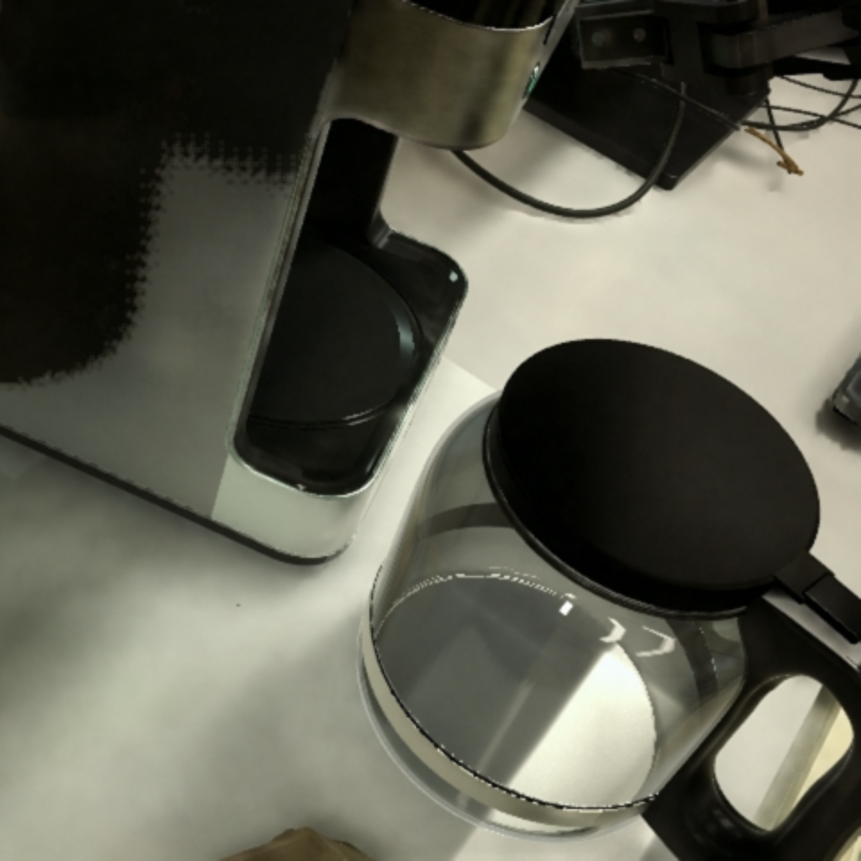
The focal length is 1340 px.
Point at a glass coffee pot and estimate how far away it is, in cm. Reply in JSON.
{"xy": [564, 592], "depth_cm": 44.6}
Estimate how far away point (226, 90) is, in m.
0.460
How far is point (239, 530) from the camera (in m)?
0.599
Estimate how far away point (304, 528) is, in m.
0.585
